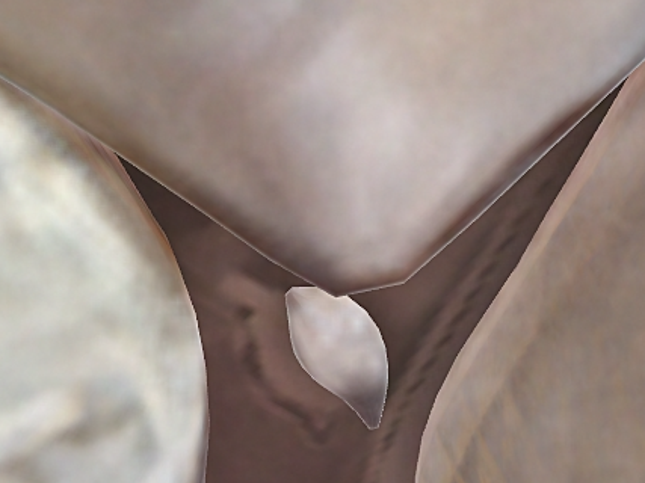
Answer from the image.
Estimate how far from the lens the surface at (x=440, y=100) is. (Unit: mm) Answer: about 137 millimeters
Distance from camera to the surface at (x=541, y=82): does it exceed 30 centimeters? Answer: no
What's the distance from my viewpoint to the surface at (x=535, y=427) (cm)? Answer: about 16.1 centimeters
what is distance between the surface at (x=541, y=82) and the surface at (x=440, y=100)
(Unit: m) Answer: about 0.013 meters
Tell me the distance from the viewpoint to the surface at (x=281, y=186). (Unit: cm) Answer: about 13.8 centimeters
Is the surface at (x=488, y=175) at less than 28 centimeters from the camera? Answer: yes
